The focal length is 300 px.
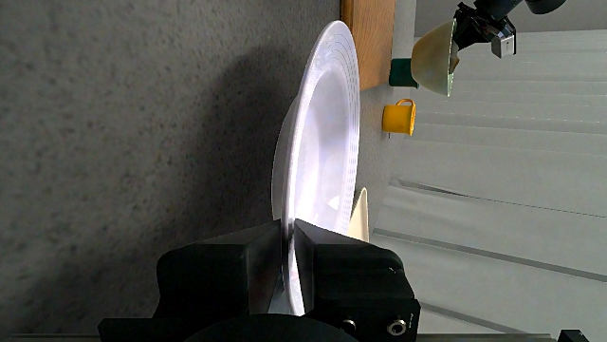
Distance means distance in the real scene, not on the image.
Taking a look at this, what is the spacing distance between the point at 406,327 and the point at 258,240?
0.055 m

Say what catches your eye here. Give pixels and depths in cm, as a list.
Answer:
- bowl (423, 59): 52.8 cm
- yellow mug (397, 118): 73.7 cm

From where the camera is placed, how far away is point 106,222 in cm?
14.7

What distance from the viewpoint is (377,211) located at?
87.7 cm

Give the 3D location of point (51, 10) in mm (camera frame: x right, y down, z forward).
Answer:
(-97, -61, 116)

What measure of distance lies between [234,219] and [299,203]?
0.180 ft

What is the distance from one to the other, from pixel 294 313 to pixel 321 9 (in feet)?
1.035

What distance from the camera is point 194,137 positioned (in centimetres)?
19.2

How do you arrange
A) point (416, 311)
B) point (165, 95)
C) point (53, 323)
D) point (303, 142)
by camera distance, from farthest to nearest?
point (303, 142) > point (165, 95) > point (53, 323) > point (416, 311)

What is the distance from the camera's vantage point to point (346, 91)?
0.280 metres

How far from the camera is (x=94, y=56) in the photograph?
0.132 meters

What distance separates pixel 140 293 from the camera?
170 mm

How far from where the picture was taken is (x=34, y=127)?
0.116 m

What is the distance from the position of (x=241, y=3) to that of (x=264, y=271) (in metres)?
0.188

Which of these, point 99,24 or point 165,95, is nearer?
point 99,24

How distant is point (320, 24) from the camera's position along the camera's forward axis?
0.343 m

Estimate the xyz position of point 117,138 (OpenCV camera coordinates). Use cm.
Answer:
(-9.0, -1.6, 14.6)
